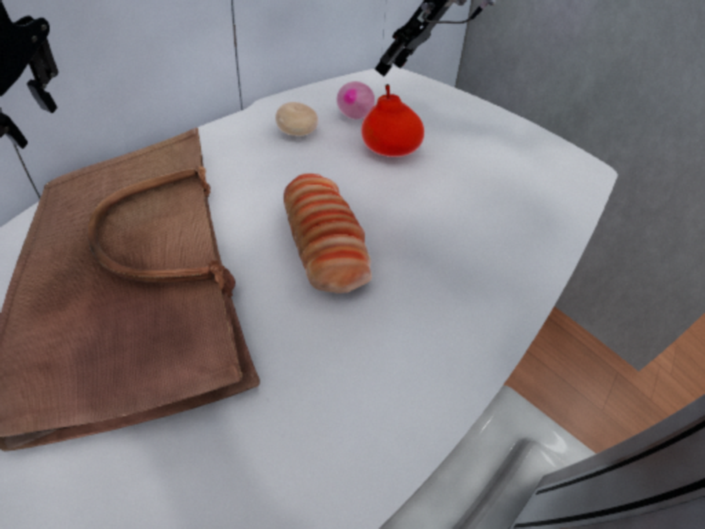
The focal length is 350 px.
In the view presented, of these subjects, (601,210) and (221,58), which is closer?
(601,210)

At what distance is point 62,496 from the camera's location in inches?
6.35

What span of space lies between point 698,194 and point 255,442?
1.176 m

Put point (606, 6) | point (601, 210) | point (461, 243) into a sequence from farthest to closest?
point (606, 6)
point (601, 210)
point (461, 243)

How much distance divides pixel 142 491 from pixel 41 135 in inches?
19.44

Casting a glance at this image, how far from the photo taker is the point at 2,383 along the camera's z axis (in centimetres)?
18.1

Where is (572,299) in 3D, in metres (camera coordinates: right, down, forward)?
(0.840, 0.134, 1.159)

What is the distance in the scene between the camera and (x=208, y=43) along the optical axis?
1.528 ft

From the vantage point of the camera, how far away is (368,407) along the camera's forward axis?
243mm

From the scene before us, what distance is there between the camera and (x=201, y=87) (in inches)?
20.06

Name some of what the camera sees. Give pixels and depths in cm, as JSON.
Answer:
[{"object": "pink round fruit", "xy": [355, 99], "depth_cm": 50.7}, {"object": "brown handbag", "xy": [98, 338], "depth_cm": 23.1}, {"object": "orange striped bread loaf", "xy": [324, 214], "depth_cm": 30.7}, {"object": "red round fruit", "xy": [397, 128], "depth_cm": 42.3}]

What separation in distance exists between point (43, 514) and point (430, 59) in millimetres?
1191

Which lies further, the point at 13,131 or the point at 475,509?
the point at 475,509

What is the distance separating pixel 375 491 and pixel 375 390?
0.251ft

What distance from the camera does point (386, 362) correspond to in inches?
10.58

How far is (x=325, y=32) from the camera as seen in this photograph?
0.611 m

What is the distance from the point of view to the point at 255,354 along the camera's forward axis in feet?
0.875

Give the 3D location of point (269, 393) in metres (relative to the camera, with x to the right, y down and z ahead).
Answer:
(-0.062, 0.096, 0.246)
